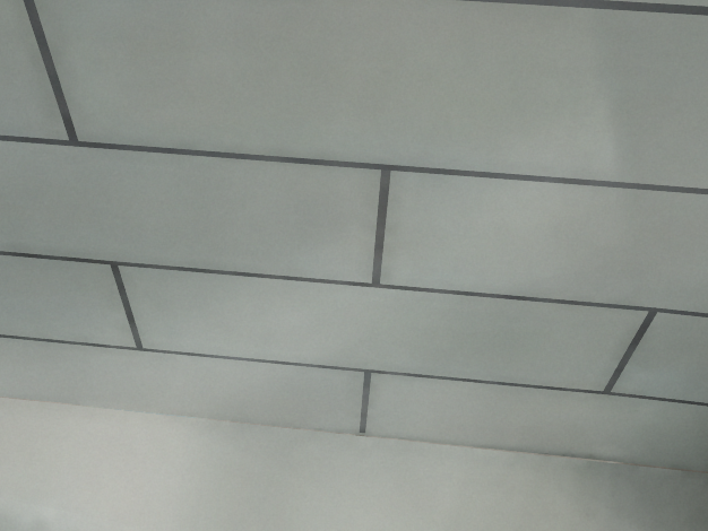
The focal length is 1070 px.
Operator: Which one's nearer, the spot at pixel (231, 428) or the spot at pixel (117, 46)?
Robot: the spot at pixel (117, 46)
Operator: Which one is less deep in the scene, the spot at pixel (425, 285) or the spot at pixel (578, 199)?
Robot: the spot at pixel (578, 199)
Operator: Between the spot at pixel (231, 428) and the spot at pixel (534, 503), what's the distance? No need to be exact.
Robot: around 8 cm
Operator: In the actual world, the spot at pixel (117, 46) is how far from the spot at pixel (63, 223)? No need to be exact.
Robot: around 5 cm
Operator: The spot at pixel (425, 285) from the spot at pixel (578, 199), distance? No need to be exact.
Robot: around 4 cm
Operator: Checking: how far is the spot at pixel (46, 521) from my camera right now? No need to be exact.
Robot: around 25 cm
